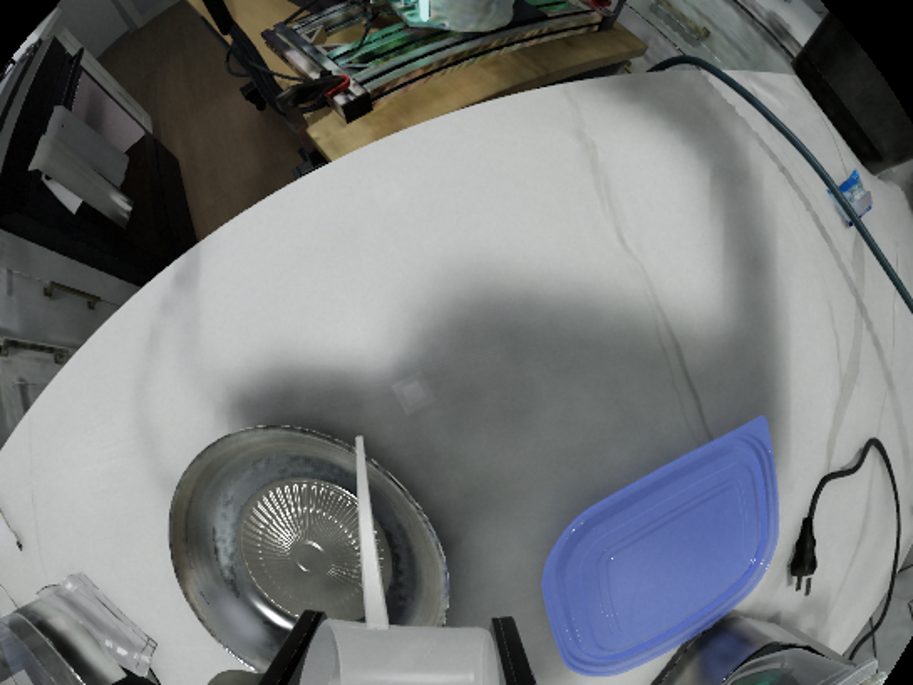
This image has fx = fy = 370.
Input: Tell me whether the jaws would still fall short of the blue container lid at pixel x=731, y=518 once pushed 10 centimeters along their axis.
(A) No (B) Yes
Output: A
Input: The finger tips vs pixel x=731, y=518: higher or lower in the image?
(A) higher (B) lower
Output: B
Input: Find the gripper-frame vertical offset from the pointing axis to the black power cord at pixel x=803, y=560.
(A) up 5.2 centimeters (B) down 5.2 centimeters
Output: B
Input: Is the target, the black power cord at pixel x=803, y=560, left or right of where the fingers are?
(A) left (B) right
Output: B
